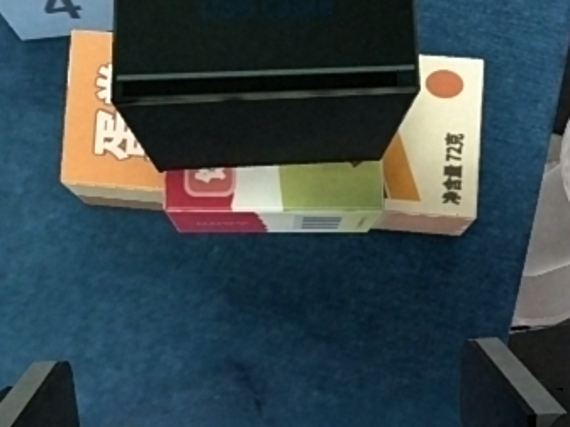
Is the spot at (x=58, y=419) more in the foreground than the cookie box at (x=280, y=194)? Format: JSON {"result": true}
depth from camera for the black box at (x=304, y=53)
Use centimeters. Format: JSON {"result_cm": 23.1}
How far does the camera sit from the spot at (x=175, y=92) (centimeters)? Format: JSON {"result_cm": 22.6}
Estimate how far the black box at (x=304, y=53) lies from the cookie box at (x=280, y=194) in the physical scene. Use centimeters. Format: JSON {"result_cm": 8.9}
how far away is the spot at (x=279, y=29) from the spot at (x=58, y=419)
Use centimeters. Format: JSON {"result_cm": 15.1}
